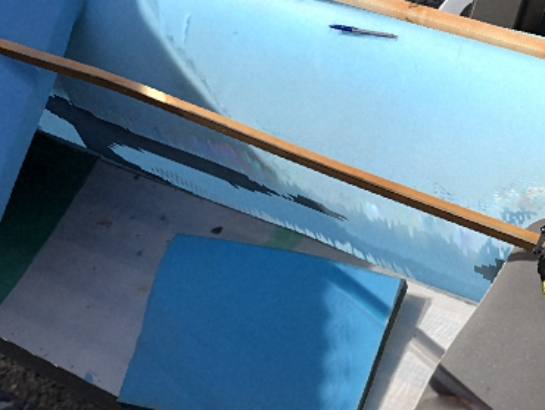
The vector from the long wooden plank at (483, 30) to the blue slab at (311, 336) has a length of 75 cm.
Between the long wooden plank at (483, 30) and the blue slab at (311, 336), the nearer to the camera turns out to be the long wooden plank.
Pixel (472, 73) lies at roughly 208 cm from the camera.
The image puts pixel (511, 130) at a depth of 204 cm.
Pixel (436, 123) sits 213 cm from the camera.
